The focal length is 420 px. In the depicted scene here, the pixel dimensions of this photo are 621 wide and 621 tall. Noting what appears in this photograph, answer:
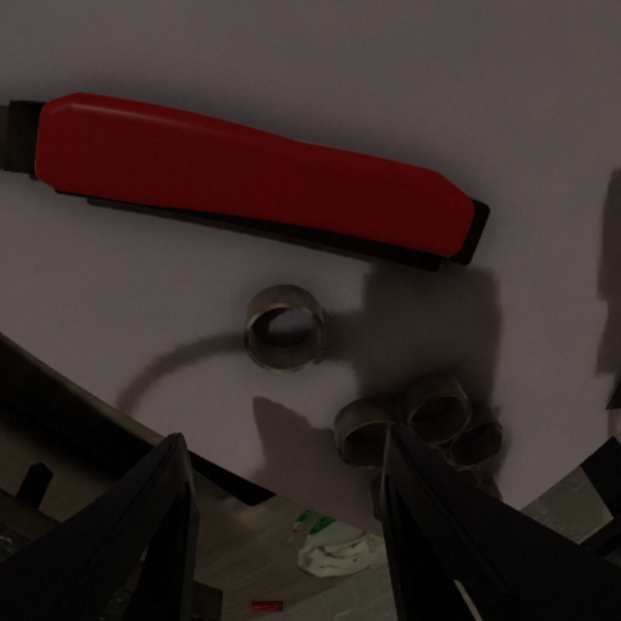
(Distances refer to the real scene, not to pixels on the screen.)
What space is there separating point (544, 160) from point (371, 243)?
0.069 m

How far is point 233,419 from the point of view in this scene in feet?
0.518

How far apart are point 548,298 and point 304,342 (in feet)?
0.312

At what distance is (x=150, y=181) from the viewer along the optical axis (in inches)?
3.94

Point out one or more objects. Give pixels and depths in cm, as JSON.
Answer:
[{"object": "single ring", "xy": [304, 354], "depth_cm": 13.7}]

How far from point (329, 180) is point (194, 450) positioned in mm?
122

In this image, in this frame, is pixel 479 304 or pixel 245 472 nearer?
pixel 479 304

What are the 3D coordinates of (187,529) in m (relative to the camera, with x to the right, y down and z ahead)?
(-0.028, 0.049, 0.083)

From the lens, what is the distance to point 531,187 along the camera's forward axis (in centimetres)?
12.4

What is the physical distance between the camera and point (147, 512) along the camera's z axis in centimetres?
6.4

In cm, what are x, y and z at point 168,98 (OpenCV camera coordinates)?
(-4.0, -6.0, 10.4)

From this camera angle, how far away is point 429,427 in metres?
0.162

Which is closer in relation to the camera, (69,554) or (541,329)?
(69,554)

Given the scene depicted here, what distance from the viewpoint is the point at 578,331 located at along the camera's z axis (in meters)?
0.153

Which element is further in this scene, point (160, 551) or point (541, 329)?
point (541, 329)

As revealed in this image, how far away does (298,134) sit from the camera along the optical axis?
113mm

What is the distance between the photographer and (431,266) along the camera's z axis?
0.391 ft

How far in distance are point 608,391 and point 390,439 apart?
156 mm
